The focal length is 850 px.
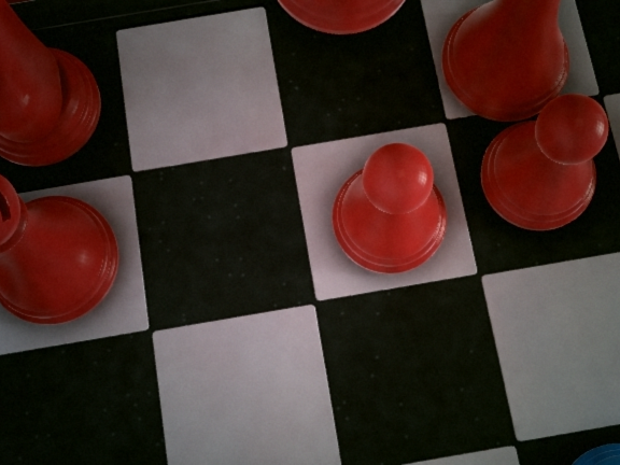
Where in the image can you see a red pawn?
[518, 181]

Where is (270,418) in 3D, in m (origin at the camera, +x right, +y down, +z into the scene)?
(-0.005, 0.023, 0.107)

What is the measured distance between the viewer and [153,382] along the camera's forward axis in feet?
0.36

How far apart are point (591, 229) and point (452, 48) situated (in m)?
0.03

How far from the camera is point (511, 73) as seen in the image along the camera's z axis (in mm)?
108

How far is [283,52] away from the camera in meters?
0.12

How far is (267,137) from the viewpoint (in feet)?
0.38

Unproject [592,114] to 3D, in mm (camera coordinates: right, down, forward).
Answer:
(31, -13, 93)

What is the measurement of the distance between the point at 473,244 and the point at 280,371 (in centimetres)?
3.0

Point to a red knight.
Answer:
[44, 123]

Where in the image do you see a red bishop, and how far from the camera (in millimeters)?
(70,237), 105 millimeters

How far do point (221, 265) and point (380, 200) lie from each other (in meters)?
0.03

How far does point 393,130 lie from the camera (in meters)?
0.12

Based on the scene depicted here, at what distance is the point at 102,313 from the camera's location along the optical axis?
0.365 ft

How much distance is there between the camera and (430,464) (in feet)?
0.35

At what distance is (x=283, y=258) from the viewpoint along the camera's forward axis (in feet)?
0.37
